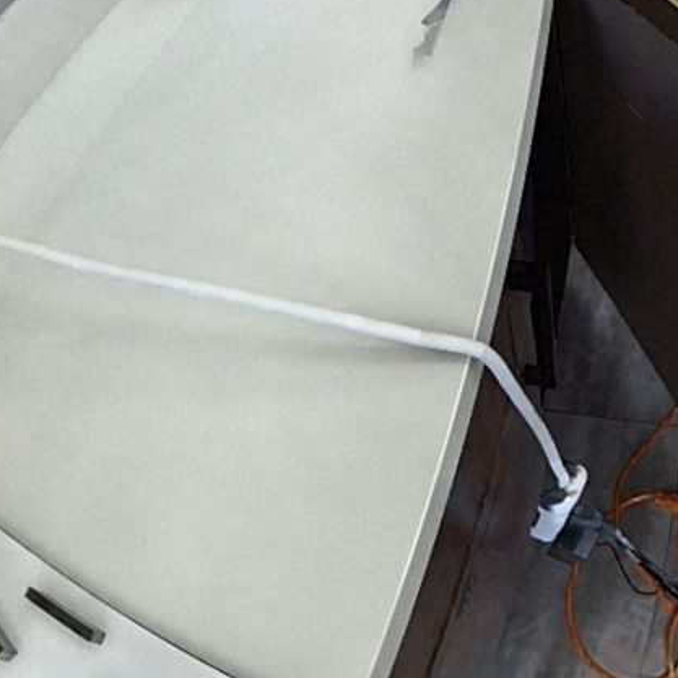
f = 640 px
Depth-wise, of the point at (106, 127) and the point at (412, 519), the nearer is the point at (412, 519).
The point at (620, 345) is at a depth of 121.0 centimetres.
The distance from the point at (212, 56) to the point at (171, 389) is 37.7 centimetres.
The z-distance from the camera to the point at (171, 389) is 40.6 centimetres.
